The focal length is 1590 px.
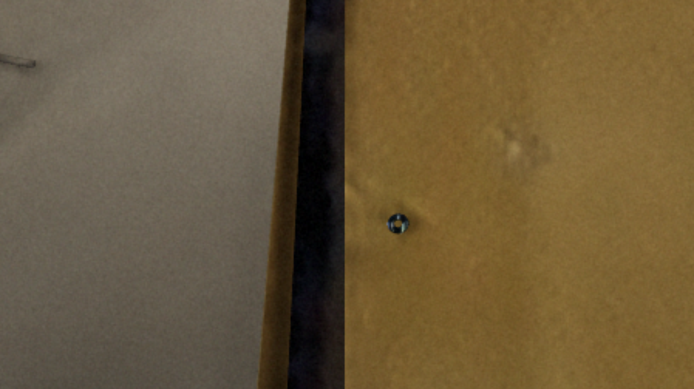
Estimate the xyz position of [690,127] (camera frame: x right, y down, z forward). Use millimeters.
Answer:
(94, -19, 441)

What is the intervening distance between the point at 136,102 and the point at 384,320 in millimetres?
1163

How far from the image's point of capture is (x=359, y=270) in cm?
43.9

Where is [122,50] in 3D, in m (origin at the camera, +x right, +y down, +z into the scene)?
(-0.226, -0.146, 1.591)

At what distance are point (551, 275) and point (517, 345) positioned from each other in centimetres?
2.1

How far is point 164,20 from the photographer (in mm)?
1597

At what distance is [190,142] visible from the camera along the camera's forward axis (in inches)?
60.81

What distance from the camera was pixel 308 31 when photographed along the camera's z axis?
0.47 meters

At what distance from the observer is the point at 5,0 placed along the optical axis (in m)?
1.63

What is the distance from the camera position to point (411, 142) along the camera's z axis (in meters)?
0.45

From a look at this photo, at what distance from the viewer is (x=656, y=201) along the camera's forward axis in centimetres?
43.5

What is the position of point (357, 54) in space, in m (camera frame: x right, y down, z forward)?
(0.003, -0.041, 0.462)

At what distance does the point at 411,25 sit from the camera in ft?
1.52

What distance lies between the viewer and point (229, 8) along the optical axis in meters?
1.59
